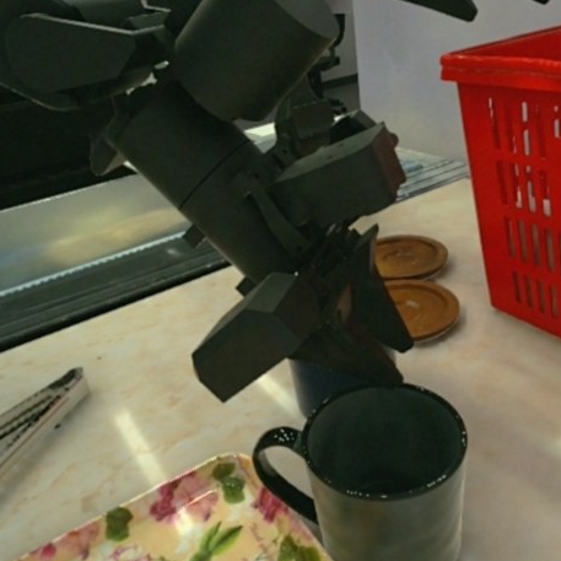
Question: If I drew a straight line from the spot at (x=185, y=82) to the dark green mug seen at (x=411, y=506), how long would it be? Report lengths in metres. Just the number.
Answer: 0.230

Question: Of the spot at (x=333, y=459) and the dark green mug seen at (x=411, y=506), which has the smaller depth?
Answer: dark green mug seen at (x=411, y=506)

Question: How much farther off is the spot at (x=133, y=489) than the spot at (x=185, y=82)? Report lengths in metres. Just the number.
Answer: 0.157

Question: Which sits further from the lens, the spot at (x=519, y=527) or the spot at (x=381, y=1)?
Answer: spot at (x=381, y=1)

